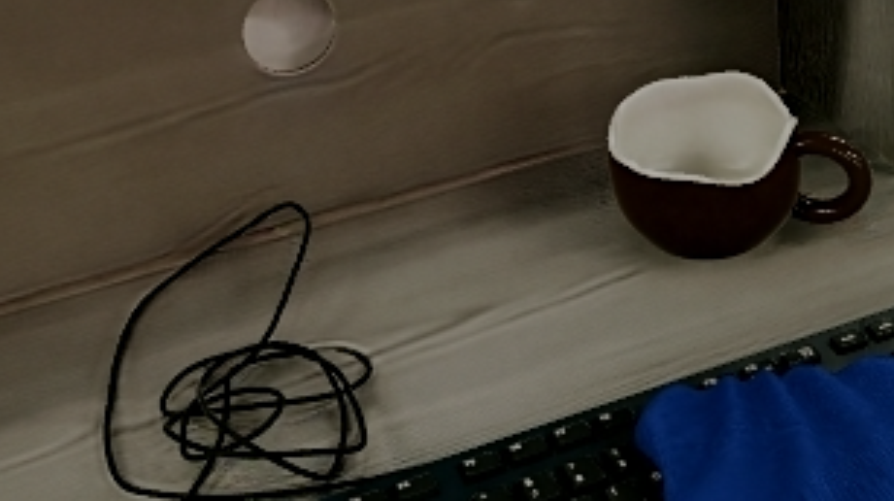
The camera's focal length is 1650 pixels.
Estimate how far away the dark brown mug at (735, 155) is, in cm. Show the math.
Actual size ≈ 10.7 cm
Edge pixels: (614, 196), (810, 131)
Apparent size = √((810 − 614)² + (196 − 131)²) = 206 px
Distance from the camera = focal length × actual size ÷ apparent size = 1650 × 10.7 ÷ 206 = 85.7 cm
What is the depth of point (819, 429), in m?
0.668
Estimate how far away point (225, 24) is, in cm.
87.2
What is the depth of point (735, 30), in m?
1.012
